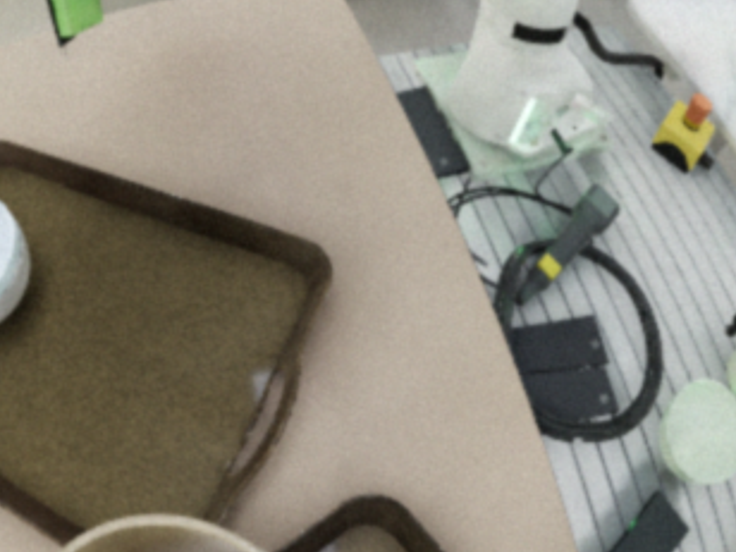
[request] Give the 3D distance separating the emergency stop button @ (689, 139) and point (589, 546).
[1] 117.4 centimetres
[2] 255.8 centimetres
[3] 53.9 centimetres
[4] 557.2 centimetres
[reply] [3] 53.9 centimetres
[request] Estimate depth: the emergency stop button @ (689, 139).
[1] 15.8 centimetres
[2] 68.1 centimetres
[3] 25.8 centimetres
[4] 41.9 centimetres
[reply] [2] 68.1 centimetres
[request] Estimate depth: the green bowl @ (713, 455).
[1] 162.8 centimetres
[2] 52.6 centimetres
[3] 92.6 centimetres
[reply] [2] 52.6 centimetres
[request] The black slab @ (577, 342) is how far from the camera?
[1] 28.0 centimetres
[2] 261.5 centimetres
[3] 124.2 centimetres
[4] 59.0 centimetres
[reply] [4] 59.0 centimetres
[request] For this image, determine the depth of point (476, 39).
[1] 14.0 centimetres
[2] 62.1 centimetres
[3] 29.5 centimetres
[reply] [2] 62.1 centimetres
